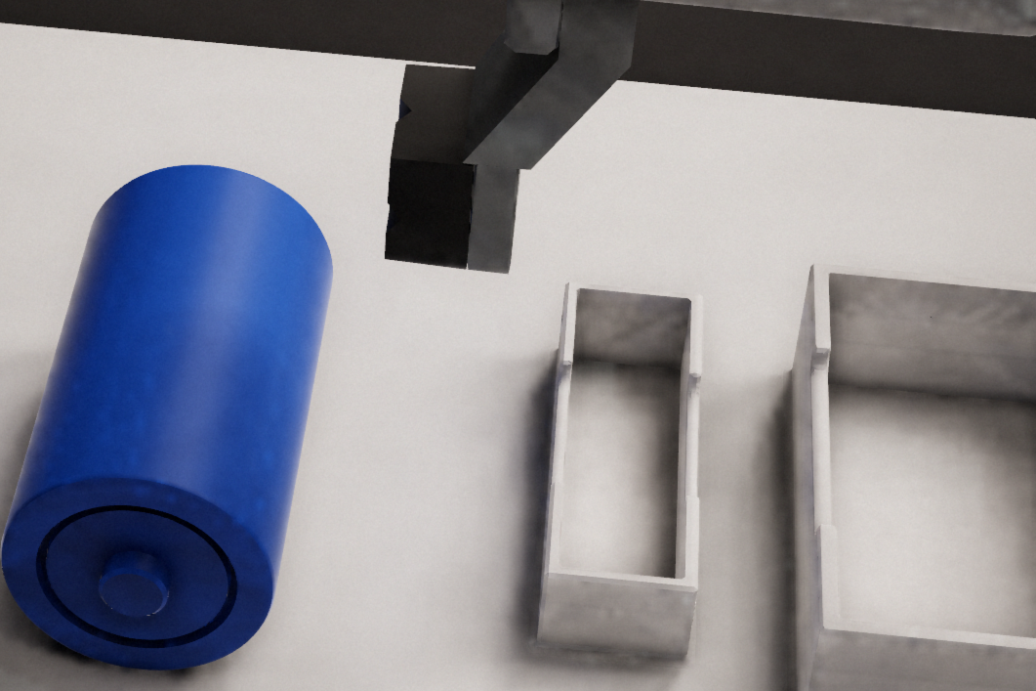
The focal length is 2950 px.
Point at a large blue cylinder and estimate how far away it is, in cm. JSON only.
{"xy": [166, 403], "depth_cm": 34.6}
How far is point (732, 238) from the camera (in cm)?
42.6
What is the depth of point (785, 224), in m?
0.429
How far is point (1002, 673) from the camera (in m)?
0.343
